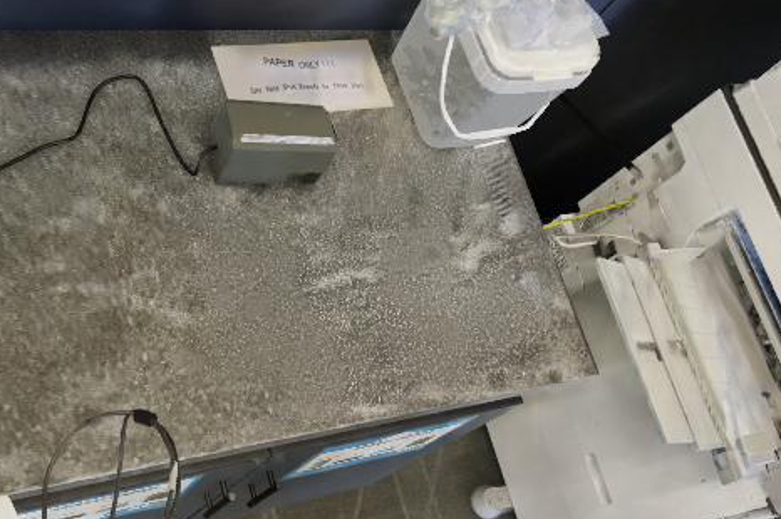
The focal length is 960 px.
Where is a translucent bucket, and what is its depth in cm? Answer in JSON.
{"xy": [443, 94], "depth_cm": 139.4}
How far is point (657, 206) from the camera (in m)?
1.741
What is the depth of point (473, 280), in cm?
143.6
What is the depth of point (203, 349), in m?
1.233
